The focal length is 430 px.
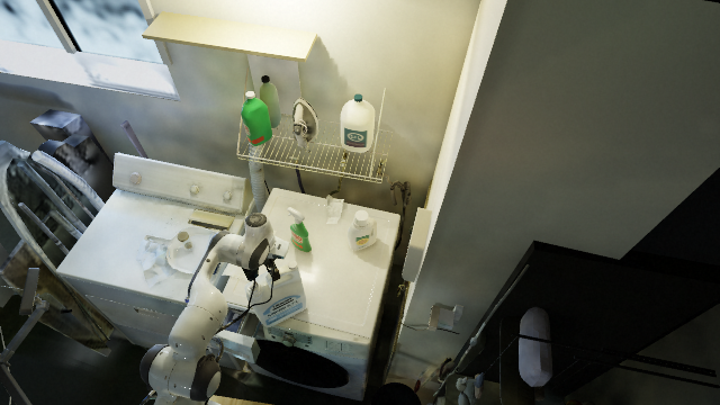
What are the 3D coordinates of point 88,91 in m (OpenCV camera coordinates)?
(-1.483, -0.605, 2.358)

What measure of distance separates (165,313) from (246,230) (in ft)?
3.495

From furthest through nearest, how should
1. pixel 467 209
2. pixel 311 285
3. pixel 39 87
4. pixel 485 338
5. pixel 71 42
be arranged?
1. pixel 39 87
2. pixel 71 42
3. pixel 311 285
4. pixel 485 338
5. pixel 467 209

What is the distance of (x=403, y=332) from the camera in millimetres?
1719

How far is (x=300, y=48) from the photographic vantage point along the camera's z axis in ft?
5.621

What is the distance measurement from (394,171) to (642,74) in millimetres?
1734

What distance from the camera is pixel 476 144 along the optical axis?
84.6cm

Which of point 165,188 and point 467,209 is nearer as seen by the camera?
point 467,209

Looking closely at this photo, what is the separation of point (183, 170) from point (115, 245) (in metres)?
0.492

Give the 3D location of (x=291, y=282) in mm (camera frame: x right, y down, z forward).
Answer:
(-273, 323, 1733)

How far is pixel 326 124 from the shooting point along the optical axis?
2154mm

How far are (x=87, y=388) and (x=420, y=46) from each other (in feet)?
8.914

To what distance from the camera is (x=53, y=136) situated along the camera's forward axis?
251.0cm

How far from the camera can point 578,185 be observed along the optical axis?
2.818ft

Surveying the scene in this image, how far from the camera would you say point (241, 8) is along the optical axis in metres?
1.764

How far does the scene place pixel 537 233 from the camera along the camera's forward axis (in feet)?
3.320

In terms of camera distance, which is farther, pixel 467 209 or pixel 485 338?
pixel 485 338
